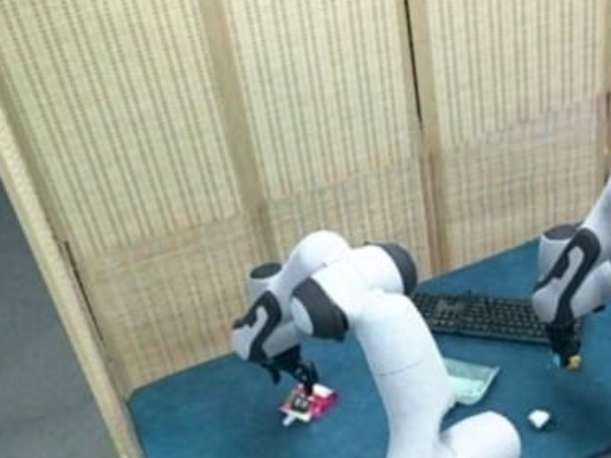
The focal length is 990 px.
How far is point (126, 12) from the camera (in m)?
2.200
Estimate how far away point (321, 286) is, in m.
1.557
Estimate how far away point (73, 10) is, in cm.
215.7
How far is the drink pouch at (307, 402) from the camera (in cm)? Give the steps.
Physical size ≈ 10.0 cm
Edge pixels: (293, 416), (323, 387)
Size in pixels = √((323 - 293)² + (416 - 387)²) = 42 px
Depth = focal length × physical size / size in pixels = 990 × 10.0 / 42 = 235.7 cm
